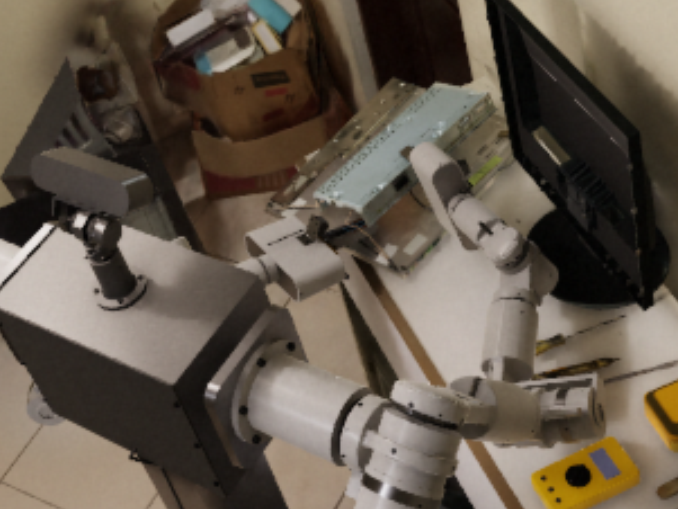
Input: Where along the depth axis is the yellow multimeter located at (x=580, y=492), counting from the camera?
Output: 1.81m
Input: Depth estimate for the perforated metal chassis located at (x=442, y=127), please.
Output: 2.23m
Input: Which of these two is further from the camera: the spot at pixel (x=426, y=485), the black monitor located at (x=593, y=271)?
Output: The black monitor located at (x=593, y=271)
